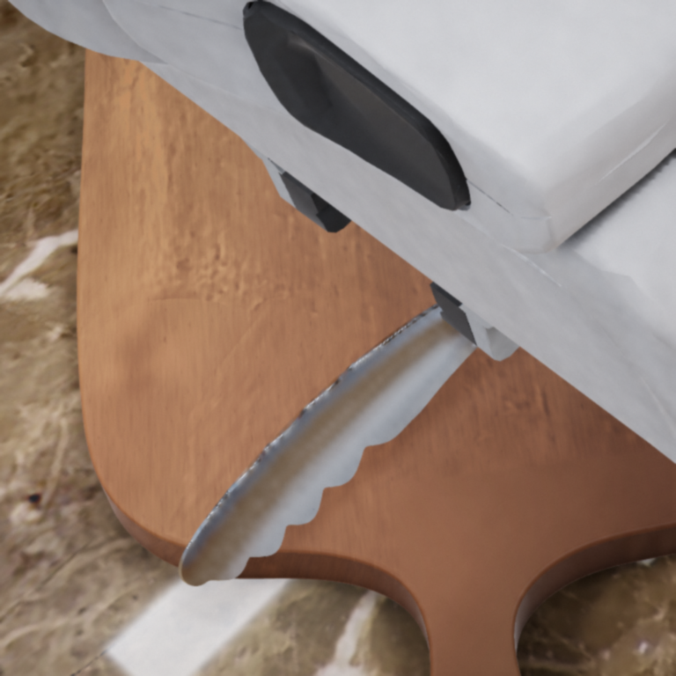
depth of pixel (403, 10)
~179 millimeters
farther from camera: pixel (433, 424) than pixel (534, 33)?
Yes
Distance from pixel (433, 424) to pixel (511, 465)?
~25 millimeters
Along the viewing direction, how far away is pixel (257, 350)?
~472 millimeters
